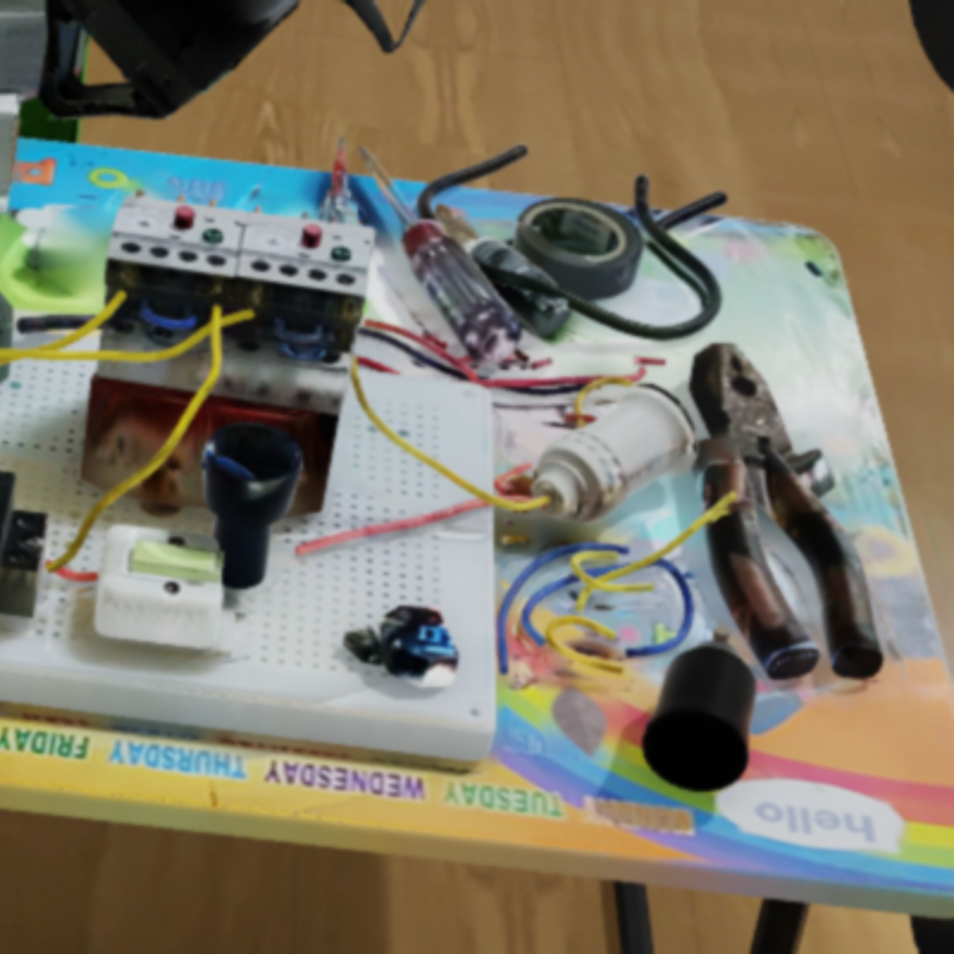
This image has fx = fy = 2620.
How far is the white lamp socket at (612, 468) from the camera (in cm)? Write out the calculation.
Real size ≈ 3.1 cm
Edges: (584, 427), (631, 495)
Size in the image = √((631 − 584)² + (495 − 427)²) = 83 px
Distance = focal length × real size ÷ size in the image = 2620 × 3.1 ÷ 83 = 97.9 cm
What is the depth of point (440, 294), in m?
1.061
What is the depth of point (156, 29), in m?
0.883
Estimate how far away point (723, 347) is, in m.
1.056
